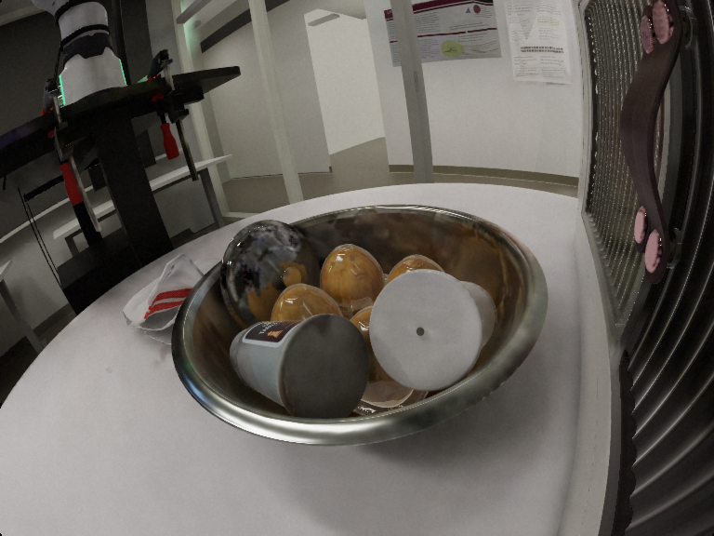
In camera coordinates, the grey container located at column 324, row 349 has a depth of one hundred twelve millimetres.
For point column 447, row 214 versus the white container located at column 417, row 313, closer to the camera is the white container located at column 417, row 313.
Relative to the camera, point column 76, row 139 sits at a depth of three hundred thirty-two millimetres.
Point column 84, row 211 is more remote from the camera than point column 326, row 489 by eight hundred fifty-two millimetres.
